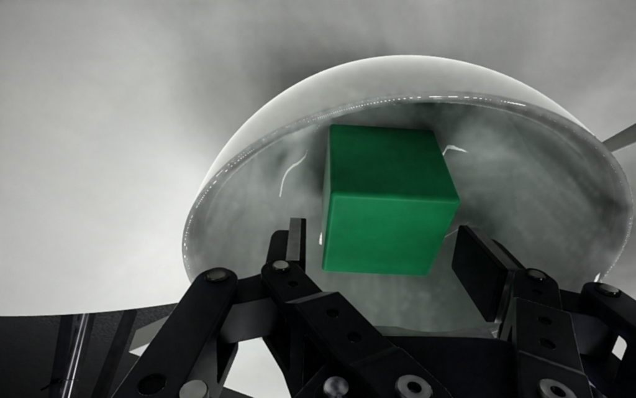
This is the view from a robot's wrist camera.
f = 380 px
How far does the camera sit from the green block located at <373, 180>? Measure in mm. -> 147
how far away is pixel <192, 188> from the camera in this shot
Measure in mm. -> 221
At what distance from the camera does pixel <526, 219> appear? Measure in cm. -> 16.9
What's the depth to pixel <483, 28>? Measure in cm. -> 15.3
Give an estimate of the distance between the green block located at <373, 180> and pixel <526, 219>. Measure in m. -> 0.077
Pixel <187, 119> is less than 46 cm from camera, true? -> Yes
